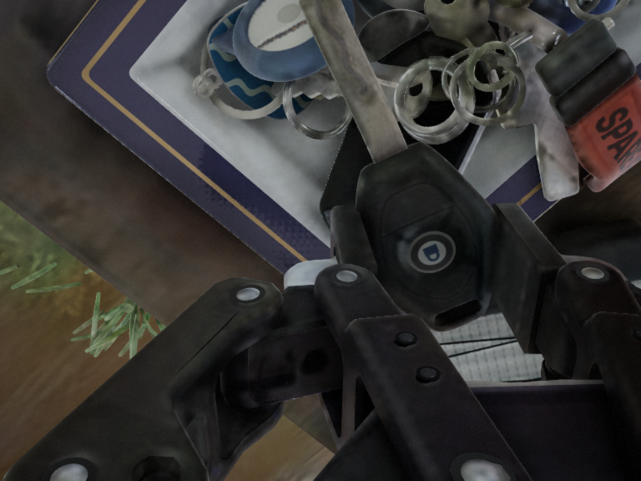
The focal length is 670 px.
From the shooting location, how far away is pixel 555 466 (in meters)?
0.083

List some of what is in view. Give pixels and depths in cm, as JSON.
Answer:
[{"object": "small pine", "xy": [97, 344], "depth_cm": 65.1}, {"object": "black car key", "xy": [424, 204], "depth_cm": 15.7}]

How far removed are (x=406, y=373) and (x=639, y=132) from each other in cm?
12.2

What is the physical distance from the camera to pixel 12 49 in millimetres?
217

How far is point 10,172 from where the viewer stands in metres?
0.235

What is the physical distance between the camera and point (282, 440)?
1.264 metres

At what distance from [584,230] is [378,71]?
0.344 ft

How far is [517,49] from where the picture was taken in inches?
7.61

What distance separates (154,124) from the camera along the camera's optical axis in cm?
20.3

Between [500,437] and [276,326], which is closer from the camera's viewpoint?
[500,437]

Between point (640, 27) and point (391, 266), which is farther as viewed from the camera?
point (640, 27)

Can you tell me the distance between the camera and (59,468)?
79 millimetres

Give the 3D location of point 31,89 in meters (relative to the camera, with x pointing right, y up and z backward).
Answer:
(-0.096, 0.050, -0.223)

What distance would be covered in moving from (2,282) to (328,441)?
3.180ft

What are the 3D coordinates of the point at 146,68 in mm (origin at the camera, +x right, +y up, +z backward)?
(-52, 51, -201)

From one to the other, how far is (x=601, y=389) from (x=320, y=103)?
0.148 metres

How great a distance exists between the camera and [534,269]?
13.9 cm

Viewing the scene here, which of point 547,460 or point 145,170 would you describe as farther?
point 145,170
